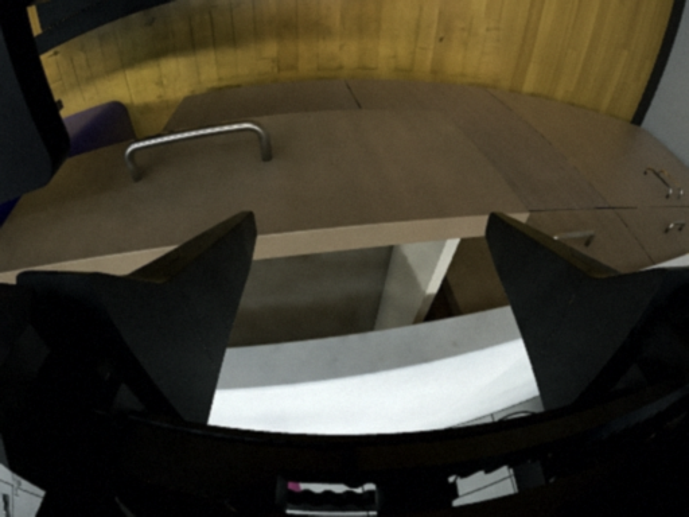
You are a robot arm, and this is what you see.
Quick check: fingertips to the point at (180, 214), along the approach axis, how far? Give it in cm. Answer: 5.6 cm
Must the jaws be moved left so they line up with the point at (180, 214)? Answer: yes
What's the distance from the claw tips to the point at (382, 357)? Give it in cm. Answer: 15.9 cm
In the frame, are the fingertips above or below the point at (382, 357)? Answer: above
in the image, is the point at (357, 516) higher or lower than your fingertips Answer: lower
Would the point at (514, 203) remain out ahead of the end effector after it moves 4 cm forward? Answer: yes
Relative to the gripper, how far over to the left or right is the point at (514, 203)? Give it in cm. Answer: right by 10.4 cm
